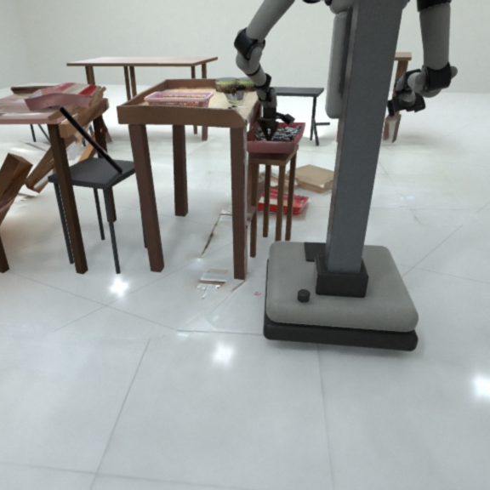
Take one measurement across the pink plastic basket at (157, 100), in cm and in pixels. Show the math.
Physical span ≈ 24.2 cm
Edge pixels: (143, 99), (210, 99)
Span in pixels = 210 − 143 = 67 px
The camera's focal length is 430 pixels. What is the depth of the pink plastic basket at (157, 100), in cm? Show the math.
Distance = focal length × physical span ÷ span in pixels = 430 × 24.2 ÷ 67 = 155.3 cm
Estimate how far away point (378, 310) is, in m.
1.346
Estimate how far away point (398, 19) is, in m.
1.034
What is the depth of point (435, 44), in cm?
125.0
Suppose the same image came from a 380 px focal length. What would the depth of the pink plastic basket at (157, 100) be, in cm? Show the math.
Distance = focal length × physical span ÷ span in pixels = 380 × 24.2 ÷ 67 = 137.3 cm
